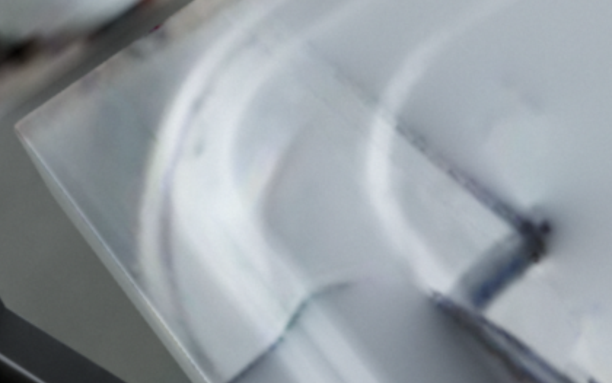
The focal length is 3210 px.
Tell me the distance between point x=516, y=294 and point x=299, y=53.
a) 6 inches
b) 4 inches
c) 11 inches
b
Roughly how far is point x=335, y=324 from point x=88, y=163 in the actual scene?
a) 3 inches
b) 2 inches
a
what depth is point x=88, y=163 at
a) 51 inches
b) 31 inches
b
From the camera, how far is point x=516, y=294?
a) 10 inches
b) 30 inches
c) 21 inches
d) 14 inches
b
Give me the direct distance from point x=450, y=372 to point x=137, y=281.
a) 12 inches
b) 2 inches
c) 6 inches
d) 3 inches
d
Depth estimate for point x=450, y=372, please.
a) 30 inches
b) 19 inches
c) 12 inches
a
